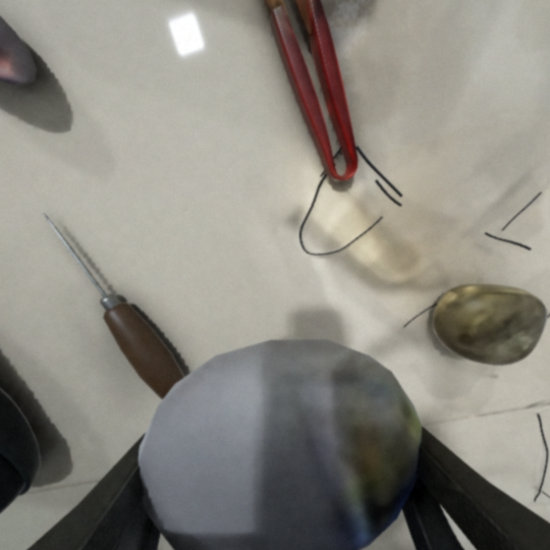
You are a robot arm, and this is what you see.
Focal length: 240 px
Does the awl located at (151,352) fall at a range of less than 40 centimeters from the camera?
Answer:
Yep.
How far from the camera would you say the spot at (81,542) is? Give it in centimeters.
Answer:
Its depth is about 5 centimeters.
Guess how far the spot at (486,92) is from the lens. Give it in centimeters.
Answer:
About 14 centimeters.
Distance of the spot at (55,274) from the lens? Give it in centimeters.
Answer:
Approximately 15 centimeters.
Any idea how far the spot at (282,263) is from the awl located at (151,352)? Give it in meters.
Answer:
0.10 meters or so.
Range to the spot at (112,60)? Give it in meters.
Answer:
0.12 meters or so.
